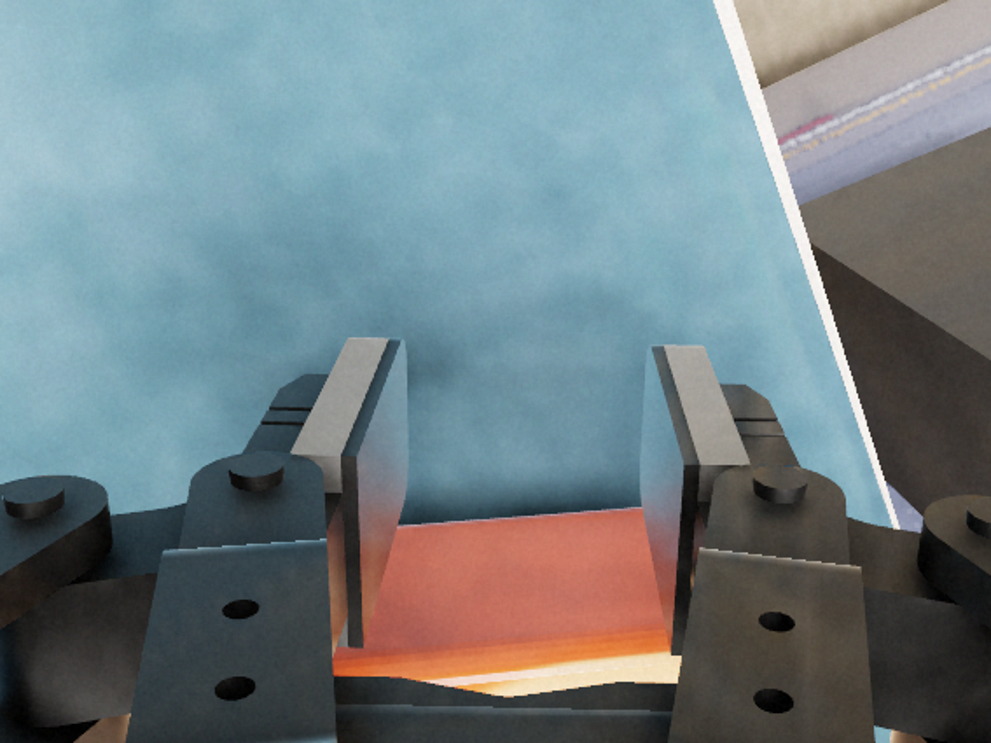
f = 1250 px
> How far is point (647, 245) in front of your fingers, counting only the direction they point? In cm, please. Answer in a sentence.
Counting only the direction the gripper points, point (647, 245) is ahead of the jaw tips by 3.9 cm.
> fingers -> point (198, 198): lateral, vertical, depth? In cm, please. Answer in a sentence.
Your fingertips get to point (198, 198) if you move the hand 4.5 cm to the left, 2.3 cm up and 2.6 cm forward.
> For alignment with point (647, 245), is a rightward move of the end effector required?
yes
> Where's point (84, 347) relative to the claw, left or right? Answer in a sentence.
To reach point (84, 347), the hand has to go left.
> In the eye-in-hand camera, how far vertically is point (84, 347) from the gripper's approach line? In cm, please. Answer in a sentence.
In the gripper's own frame, point (84, 347)'s up/down displacement from the approach line is 0.3 cm up.
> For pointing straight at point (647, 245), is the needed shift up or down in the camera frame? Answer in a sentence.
To line up on point (647, 245), the camera view shows the gripper should go up.
